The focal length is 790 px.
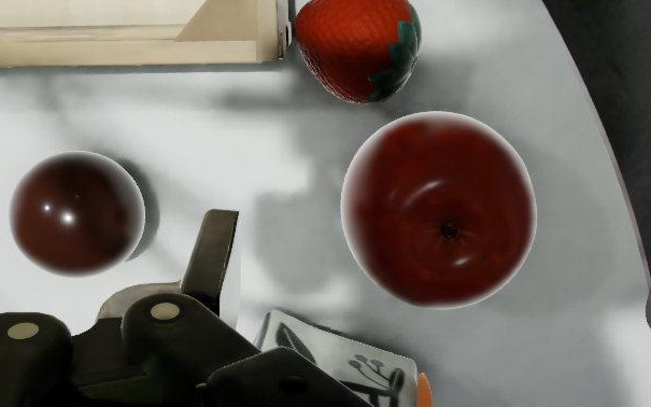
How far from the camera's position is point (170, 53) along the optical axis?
0.278 m

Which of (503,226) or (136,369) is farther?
(503,226)

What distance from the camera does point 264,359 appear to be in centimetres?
9.6

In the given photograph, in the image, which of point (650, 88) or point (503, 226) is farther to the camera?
point (650, 88)

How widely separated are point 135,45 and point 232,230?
0.153 m

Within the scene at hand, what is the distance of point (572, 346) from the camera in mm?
372

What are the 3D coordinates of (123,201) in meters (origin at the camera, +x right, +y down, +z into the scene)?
(-0.080, -0.001, 0.315)

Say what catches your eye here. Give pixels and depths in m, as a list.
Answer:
- red apple (473, 199): 0.273 m
- red toy strawberry (352, 53): 0.288 m

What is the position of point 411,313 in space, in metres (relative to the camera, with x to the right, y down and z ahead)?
(0.040, 0.051, 0.368)

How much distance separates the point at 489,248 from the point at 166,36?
137 millimetres

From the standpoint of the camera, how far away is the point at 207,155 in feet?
1.135

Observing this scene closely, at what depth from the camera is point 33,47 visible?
27.9 centimetres

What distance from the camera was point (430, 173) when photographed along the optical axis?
27.2 centimetres

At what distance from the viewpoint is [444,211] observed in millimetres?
276

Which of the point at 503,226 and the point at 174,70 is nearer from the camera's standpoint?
the point at 503,226

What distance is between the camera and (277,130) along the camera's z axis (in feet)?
1.121

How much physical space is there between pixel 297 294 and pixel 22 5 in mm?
169

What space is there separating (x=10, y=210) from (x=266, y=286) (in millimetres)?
116
